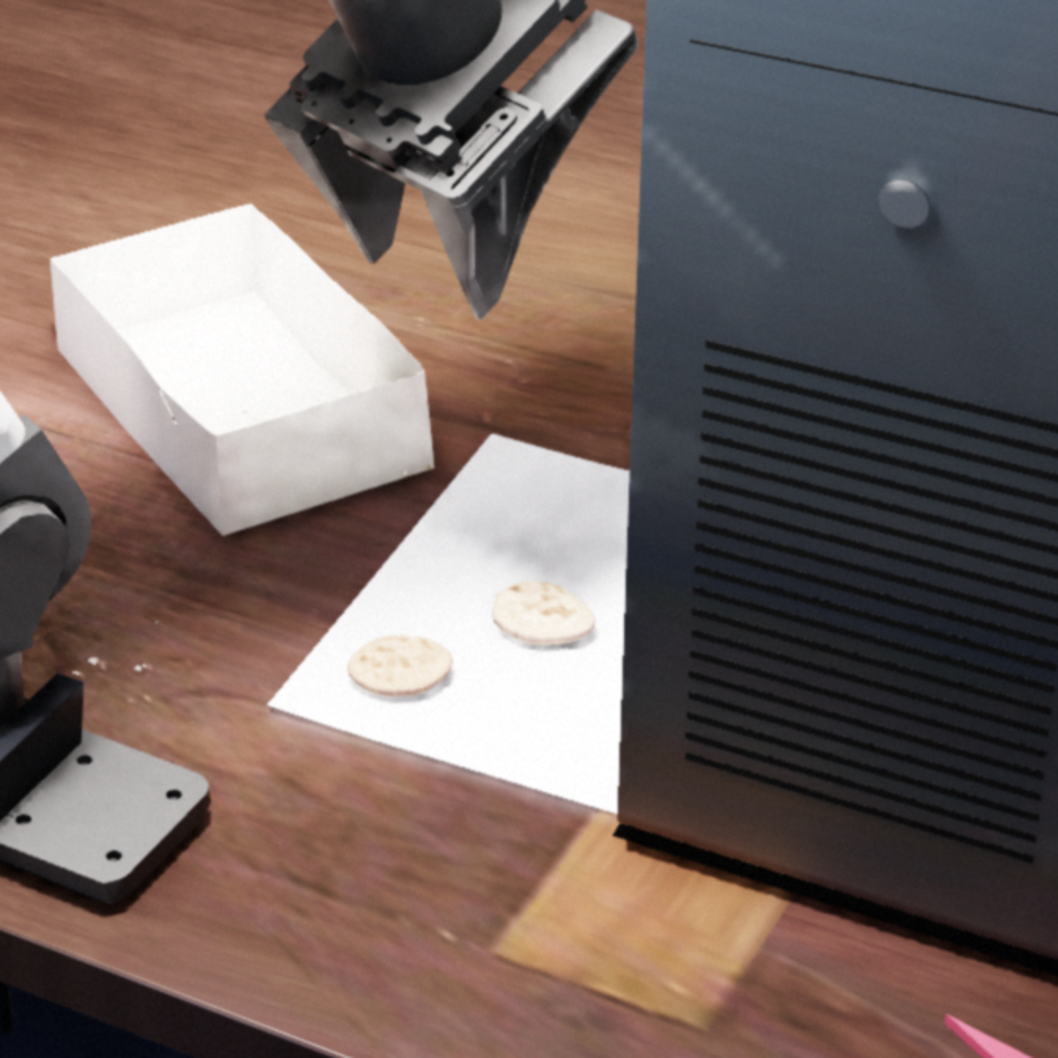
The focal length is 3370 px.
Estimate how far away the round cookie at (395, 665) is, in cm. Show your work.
True size ≈ 4.1 cm
Endpoints: (347, 665), (452, 665)
Size in the image = 452 - 347 = 105 px
Depth = focal length * true size / size in the image = 3370 * 4.1 / 105 = 131.6 cm
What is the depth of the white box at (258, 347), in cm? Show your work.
True size ≈ 11.7 cm
Endpoints: (145, 450), (333, 280)
Size in the image = sqrt((333 - 145)^2 + (450 - 280)^2) = 253 px
Depth = focal length * true size / size in the image = 3370 * 11.7 / 253 = 155.8 cm
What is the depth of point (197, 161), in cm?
168.6
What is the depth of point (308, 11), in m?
1.822
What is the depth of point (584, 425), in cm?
146.6
